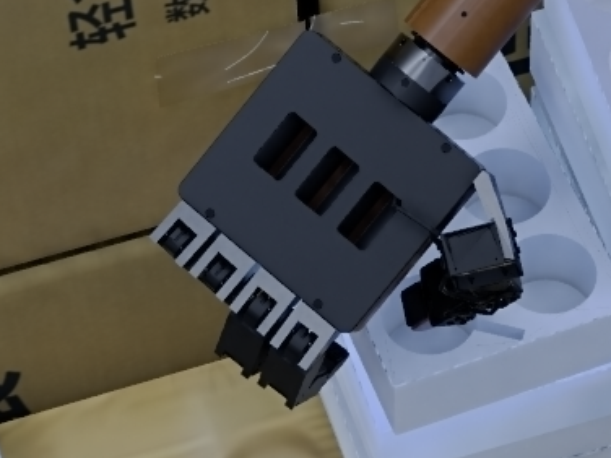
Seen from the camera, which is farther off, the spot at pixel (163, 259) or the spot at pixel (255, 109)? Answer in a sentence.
The spot at pixel (163, 259) lies farther out.
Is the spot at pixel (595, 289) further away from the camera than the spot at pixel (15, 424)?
Nope
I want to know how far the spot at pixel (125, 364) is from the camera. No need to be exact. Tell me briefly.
Depth: 203cm.
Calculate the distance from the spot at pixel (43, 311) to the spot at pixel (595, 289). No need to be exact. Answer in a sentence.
I get 41cm.
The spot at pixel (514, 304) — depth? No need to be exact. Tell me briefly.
172cm.
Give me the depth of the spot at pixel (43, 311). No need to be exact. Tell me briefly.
Depth: 195cm.
